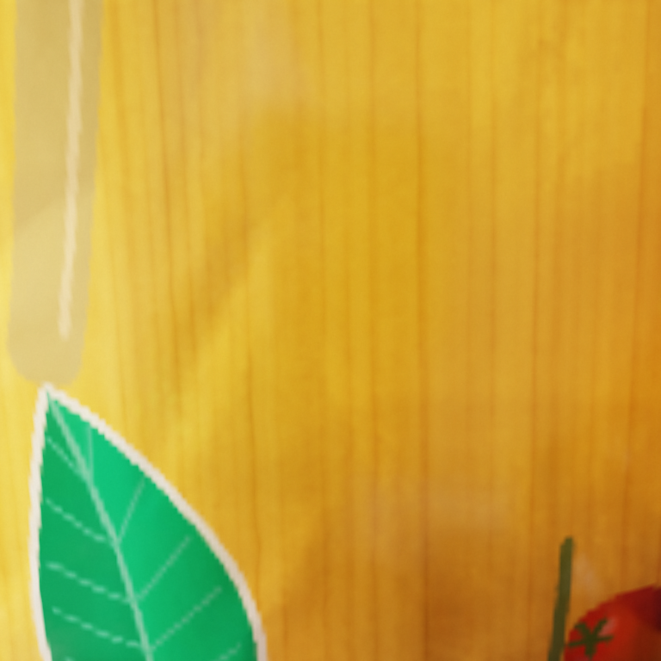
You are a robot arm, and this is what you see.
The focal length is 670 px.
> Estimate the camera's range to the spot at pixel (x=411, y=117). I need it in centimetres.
Approximately 5.5 centimetres.
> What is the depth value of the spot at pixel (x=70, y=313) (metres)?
That's 0.058 metres.
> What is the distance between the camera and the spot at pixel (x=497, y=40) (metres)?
Its depth is about 0.054 metres.
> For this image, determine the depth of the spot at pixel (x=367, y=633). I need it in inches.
Approximately 2.4 inches.
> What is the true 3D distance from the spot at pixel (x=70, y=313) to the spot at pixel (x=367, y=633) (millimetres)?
Looks like 39 millimetres.
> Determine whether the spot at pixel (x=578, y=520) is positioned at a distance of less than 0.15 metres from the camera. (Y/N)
Y.
